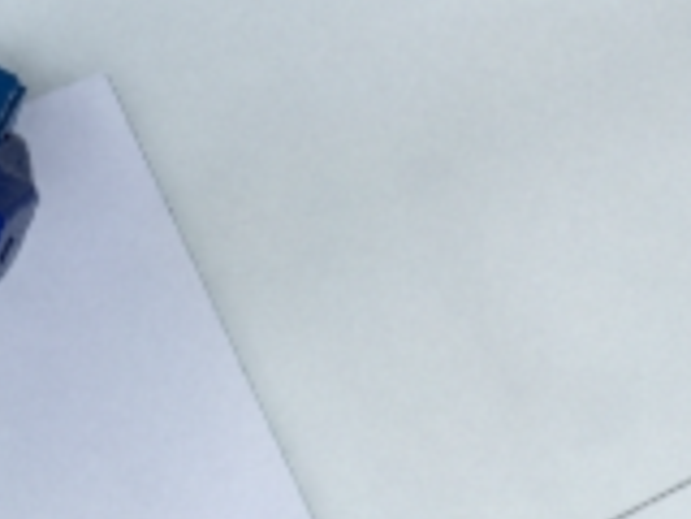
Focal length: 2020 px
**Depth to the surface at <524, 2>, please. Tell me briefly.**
Maybe 72cm.

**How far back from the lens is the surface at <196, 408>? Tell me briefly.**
68cm or so.

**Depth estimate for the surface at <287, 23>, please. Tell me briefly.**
About 70cm from the camera.

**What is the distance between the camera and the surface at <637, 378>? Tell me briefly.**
Depth: 71cm.

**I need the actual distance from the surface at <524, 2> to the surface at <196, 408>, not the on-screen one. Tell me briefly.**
About 19cm, straight-line.

